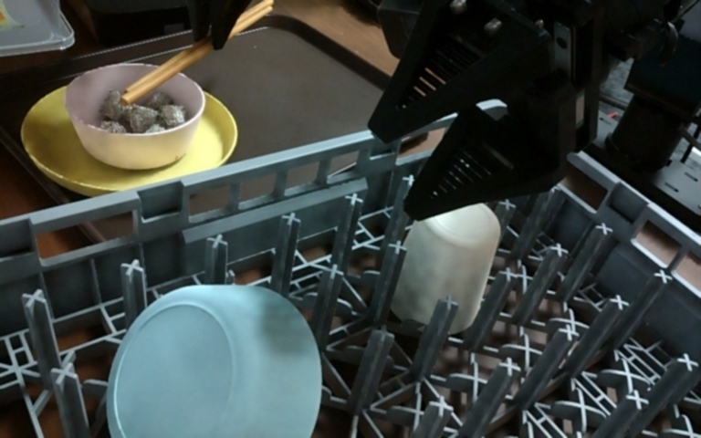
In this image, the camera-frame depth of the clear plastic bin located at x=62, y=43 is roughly 685 millimetres.
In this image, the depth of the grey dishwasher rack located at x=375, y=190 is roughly 551 millimetres.
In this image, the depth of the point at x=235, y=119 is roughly 644 millimetres.
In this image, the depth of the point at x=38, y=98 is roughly 614 millimetres.
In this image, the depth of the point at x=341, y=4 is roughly 921 millimetres.
